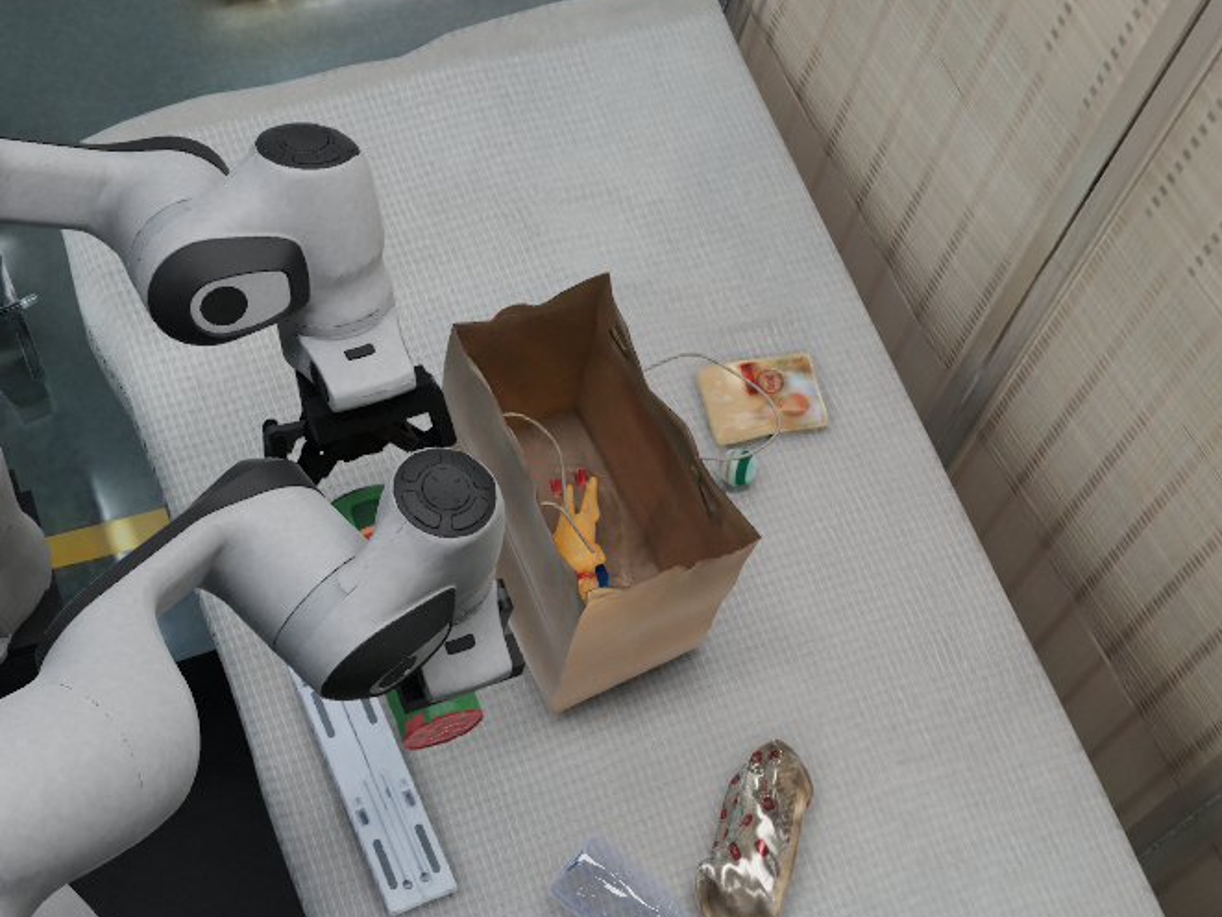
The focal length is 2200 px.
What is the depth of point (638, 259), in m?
2.234
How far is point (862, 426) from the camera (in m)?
2.194
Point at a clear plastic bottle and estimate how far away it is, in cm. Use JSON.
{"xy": [607, 879], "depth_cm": 188.6}
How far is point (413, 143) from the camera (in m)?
2.251
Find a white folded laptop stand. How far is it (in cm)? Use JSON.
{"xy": [350, 749], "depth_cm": 194.9}
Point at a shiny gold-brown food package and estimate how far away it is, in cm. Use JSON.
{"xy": [749, 869], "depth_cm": 192.2}
